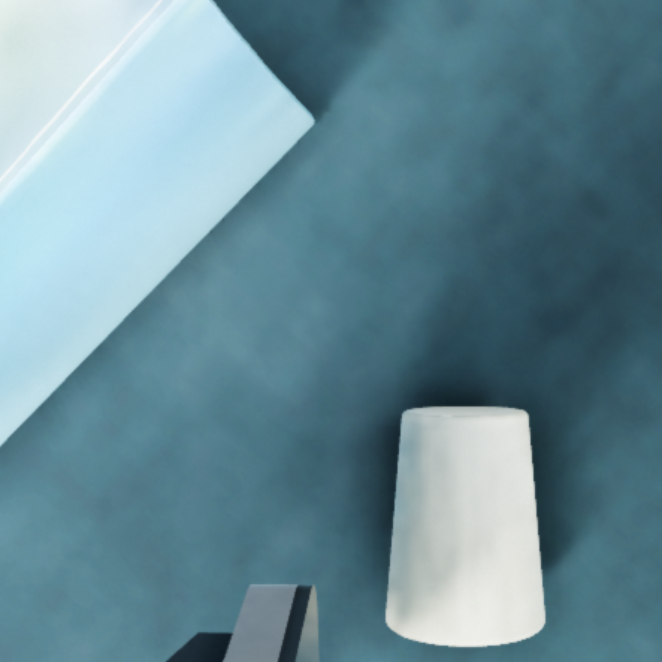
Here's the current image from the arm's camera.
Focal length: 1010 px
What's the range from the camera to the point at (605, 531)?
1. 7.3 cm
2. 4.0 cm
3. 2.2 cm
4. 13.5 cm
4. 13.5 cm
What's the range from the camera to the small white tapered cylinder @ (484, 547)?
1. 6.1 cm
2. 11.8 cm
3. 3.1 cm
4. 1.6 cm
2. 11.8 cm
What's the range from the camera to the point at (205, 565)?
1. 4.7 cm
2. 14.0 cm
3. 8.1 cm
2. 14.0 cm
What's the range from the camera to the point at (519, 136)?
1. 18.6 cm
2. 13.1 cm
2. 13.1 cm
What's the range from the camera to the point at (147, 274)?
1. 1.3 cm
2. 2.8 cm
3. 12.2 cm
4. 5.8 cm
3. 12.2 cm
